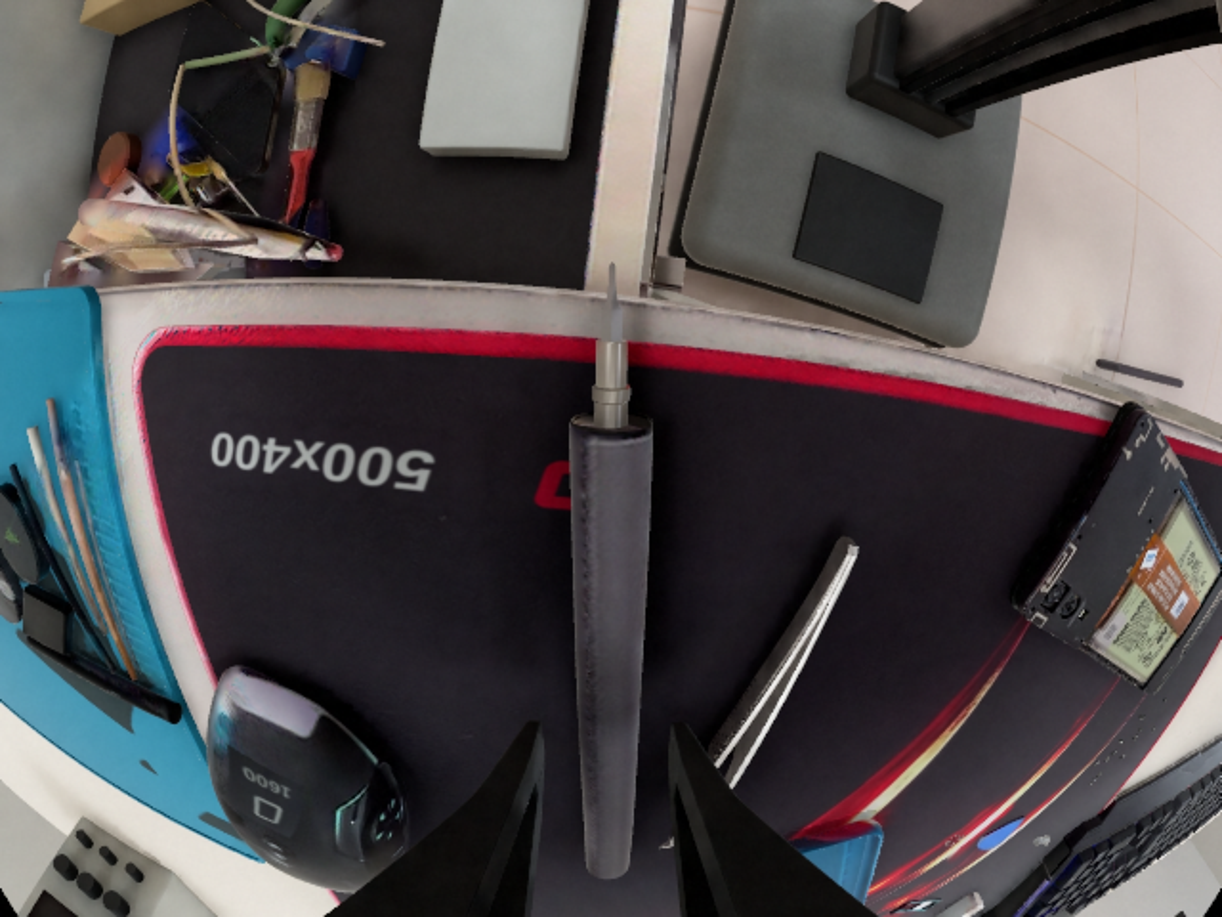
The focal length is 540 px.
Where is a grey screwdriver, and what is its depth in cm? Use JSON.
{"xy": [617, 537], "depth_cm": 10.1}
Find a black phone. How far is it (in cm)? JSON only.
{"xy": [1129, 619], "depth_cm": 12.4}
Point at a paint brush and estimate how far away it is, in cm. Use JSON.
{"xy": [317, 71], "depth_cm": 19.1}
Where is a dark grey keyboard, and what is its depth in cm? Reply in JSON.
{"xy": [1066, 853], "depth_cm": 19.4}
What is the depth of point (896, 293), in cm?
61.9
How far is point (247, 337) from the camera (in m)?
0.10
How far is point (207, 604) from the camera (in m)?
0.13
